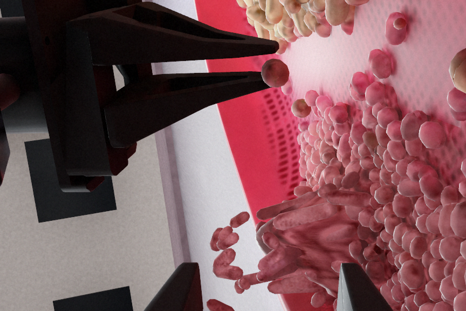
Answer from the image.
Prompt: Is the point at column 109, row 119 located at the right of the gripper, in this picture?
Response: nope

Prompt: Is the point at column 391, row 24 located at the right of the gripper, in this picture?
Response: yep

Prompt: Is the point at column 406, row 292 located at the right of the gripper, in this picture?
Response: yep

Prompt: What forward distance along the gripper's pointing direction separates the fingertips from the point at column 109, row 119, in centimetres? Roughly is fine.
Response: 15 centimetres

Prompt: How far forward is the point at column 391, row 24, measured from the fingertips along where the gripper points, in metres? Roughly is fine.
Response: 0.19 metres

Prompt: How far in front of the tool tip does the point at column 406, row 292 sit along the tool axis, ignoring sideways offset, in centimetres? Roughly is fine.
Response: 13 centimetres

